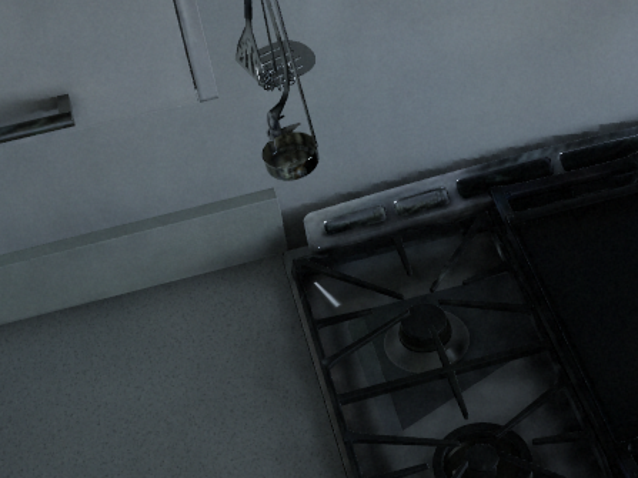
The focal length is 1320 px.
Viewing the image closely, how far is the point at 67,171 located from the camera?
5.607 ft

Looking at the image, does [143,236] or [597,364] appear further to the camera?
[143,236]

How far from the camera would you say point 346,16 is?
164.2 cm

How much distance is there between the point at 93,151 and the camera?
169.7 cm

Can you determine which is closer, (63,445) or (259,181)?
(63,445)

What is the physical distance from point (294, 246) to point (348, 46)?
1.094 feet

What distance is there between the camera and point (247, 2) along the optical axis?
141.4 centimetres

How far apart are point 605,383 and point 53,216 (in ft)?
2.440

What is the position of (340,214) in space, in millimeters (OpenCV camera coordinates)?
(29, -33, 1790)

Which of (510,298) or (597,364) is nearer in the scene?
(597,364)

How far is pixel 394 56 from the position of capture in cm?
169.7

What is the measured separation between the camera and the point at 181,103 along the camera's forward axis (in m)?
1.283

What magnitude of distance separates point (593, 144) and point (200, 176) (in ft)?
1.768

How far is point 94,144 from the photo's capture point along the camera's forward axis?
5.545 ft

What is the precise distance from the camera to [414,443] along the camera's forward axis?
152.1 cm

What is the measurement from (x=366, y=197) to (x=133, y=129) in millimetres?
330

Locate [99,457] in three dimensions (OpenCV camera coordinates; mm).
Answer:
(-267, 266, 1630)
